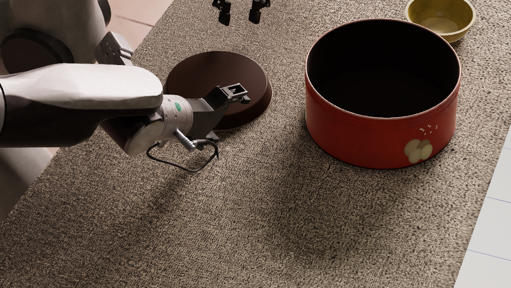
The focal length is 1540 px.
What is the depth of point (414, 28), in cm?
214.6
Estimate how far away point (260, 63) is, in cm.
222.5
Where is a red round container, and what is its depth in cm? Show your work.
Position in the image: (376, 83)
Opposite edges: (305, 93), (458, 95)
Apparent size = √((458 − 305)² + (95 − 93)²) = 153 px
Real size ≈ 20.3 cm
Distance from the camera = focal length × real size / apparent size = 1540 × 20.3 / 153 = 204.3 cm
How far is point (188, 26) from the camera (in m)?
2.29
